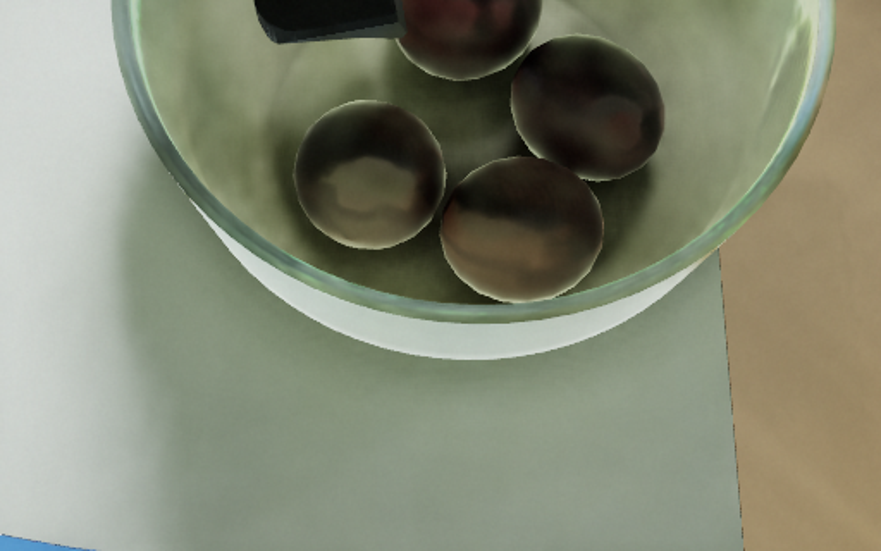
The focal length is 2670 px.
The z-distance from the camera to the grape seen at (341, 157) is 0.454 m.
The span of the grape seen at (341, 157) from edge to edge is 0.026 m.
